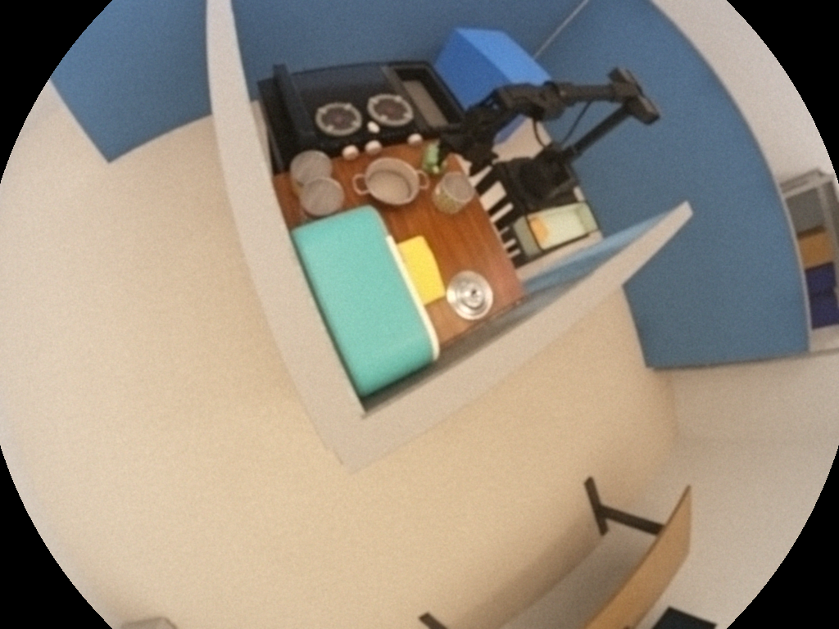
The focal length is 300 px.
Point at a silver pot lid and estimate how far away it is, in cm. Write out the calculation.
Position in the image: (473, 292)
Opposite edges: (469, 271), (469, 320)
Apparent span = 320 - 271 = 49 px
Physical span ≈ 9.2 cm
Distance from the camera = focal length · physical span / apparent span = 300 · 9.2 / 49 = 56.3 cm
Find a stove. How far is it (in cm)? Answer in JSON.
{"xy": [306, 110], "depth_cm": 47.3}
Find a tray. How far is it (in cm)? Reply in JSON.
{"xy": [564, 216], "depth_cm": 77.6}
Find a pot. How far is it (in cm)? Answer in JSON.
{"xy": [381, 181], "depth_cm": 52.6}
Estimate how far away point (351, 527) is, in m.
1.01
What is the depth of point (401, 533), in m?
1.07
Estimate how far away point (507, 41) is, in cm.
104.3
